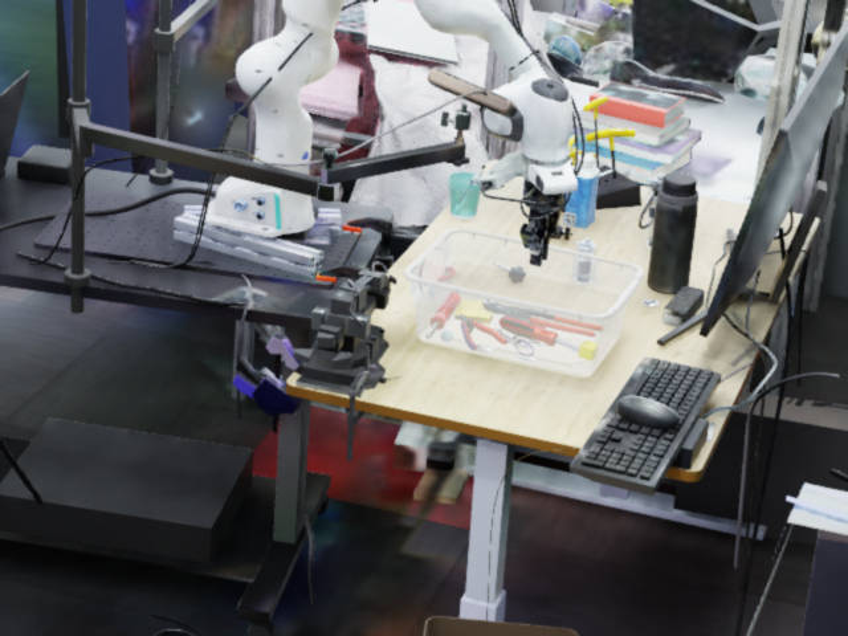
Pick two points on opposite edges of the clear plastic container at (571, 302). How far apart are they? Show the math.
Physical size ≈ 41.5 cm
Edge pixels: (402, 275), (622, 324)
Size in the image = √((622 - 402)² + (324 - 275)²) = 225 px
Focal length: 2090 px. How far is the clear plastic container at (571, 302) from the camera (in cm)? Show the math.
Depth = focal length × physical size / size in the image = 2090 × 41.5 / 225 = 385.5 cm
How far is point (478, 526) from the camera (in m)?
3.72
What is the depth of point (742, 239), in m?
3.69
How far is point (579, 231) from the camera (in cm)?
438.1
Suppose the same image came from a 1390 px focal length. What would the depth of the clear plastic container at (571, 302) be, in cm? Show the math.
Depth = focal length × physical size / size in the image = 1390 × 41.5 / 225 = 256.4 cm
